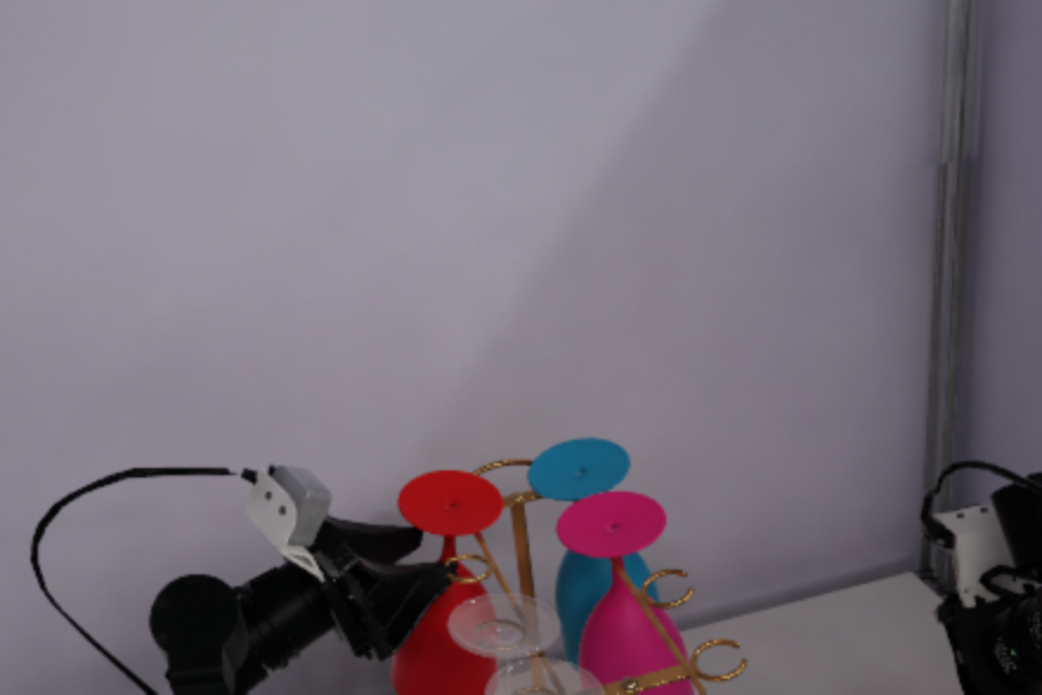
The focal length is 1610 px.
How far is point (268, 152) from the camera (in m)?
1.325
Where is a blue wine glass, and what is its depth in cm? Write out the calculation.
Position in the image: (584, 478)
Edge pixels: (529, 483), (626, 454)
Apparent size = √((626 - 529)² + (483 - 454)²) = 101 px
True size ≈ 7.5 cm
Distance = focal length × true size / apparent size = 1610 × 7.5 / 101 = 119.6 cm
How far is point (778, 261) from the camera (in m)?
1.508
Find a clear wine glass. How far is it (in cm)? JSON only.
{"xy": [490, 615], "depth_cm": 103.6}
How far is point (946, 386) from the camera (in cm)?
161.5
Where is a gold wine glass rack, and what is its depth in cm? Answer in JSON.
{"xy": [676, 674], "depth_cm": 96.6}
